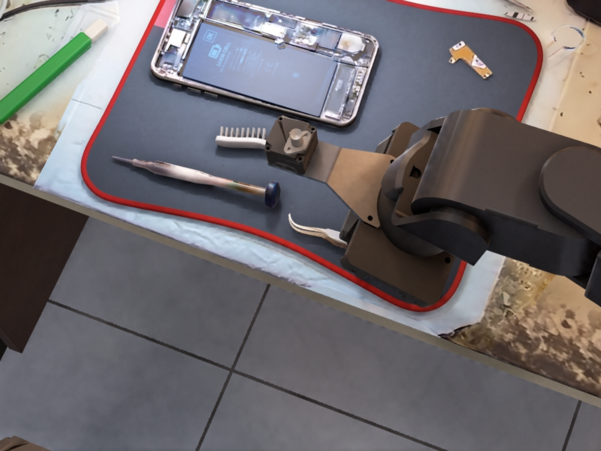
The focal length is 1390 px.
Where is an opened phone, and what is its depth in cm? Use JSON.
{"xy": [309, 84], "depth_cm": 100.7}
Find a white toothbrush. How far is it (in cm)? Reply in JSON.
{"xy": [246, 140], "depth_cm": 98.6}
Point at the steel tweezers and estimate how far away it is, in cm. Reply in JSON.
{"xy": [330, 236], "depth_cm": 95.9}
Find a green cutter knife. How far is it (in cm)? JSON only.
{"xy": [84, 40], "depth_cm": 103.0}
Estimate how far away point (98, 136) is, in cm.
100.5
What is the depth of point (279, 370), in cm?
167.8
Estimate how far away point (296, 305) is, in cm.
170.9
